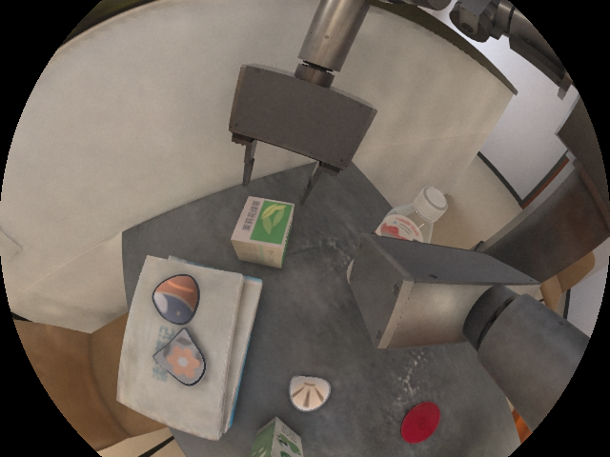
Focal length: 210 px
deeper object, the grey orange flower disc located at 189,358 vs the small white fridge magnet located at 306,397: the small white fridge magnet
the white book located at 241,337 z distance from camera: 24.0 cm
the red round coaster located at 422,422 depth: 21.3 cm
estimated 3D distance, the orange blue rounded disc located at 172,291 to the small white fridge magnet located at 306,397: 24.0 cm
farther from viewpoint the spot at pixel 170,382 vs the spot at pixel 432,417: the spot at pixel 432,417
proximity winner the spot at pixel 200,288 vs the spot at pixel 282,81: the spot at pixel 282,81
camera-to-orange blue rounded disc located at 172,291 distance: 22.7 cm
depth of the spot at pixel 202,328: 21.5 cm
